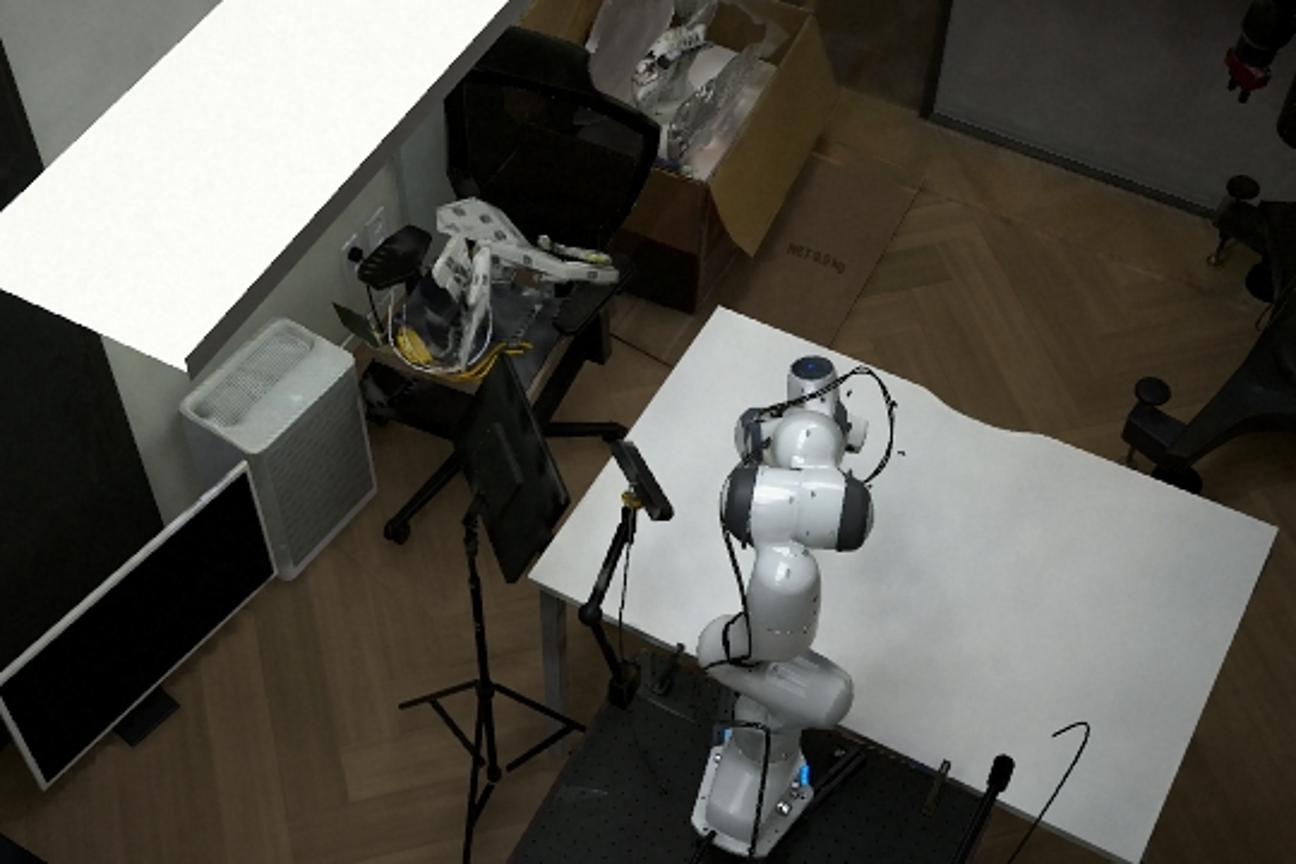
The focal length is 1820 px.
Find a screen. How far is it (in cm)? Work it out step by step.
Position in the image: (128, 661)
Edge pixels: (19, 751), (266, 535)
Size in the image = sqrt((266 - 19)**2 + (751 - 535)**2) = 328 px
True size ~ 71.1 cm
Distance = focal length * true size / size in the image = 1820 * 71.1 / 328 = 394.5 cm
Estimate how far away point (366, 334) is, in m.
4.171
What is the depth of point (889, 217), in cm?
504.2
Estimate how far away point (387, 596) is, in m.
4.343
